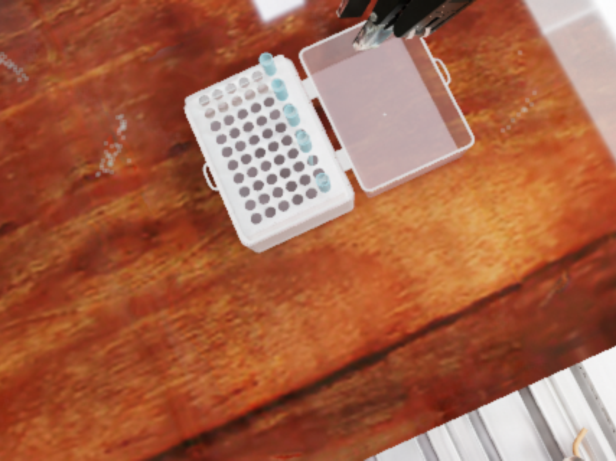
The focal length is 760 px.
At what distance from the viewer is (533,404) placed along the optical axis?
0.550m

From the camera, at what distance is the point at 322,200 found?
0.524 meters

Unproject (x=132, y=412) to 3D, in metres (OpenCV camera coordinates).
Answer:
(-0.130, 0.135, 0.567)

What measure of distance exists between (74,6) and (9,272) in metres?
0.226

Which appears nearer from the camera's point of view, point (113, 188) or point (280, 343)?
point (280, 343)

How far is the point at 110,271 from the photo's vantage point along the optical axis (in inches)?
23.24

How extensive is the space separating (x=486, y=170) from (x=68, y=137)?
331 mm

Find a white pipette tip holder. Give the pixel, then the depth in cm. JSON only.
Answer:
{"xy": [385, 98], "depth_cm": 59.1}

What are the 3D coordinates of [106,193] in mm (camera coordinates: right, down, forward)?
(-158, -29, 603)

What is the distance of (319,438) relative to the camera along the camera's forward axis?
0.549 meters

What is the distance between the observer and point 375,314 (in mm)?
562

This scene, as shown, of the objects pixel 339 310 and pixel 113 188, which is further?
pixel 113 188

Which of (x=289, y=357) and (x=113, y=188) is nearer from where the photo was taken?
(x=289, y=357)

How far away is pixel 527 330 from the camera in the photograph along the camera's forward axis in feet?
1.799

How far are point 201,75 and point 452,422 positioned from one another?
33.0cm

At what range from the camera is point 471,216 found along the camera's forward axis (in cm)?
56.9

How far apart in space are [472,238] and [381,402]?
0.138 metres

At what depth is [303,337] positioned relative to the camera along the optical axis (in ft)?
1.852
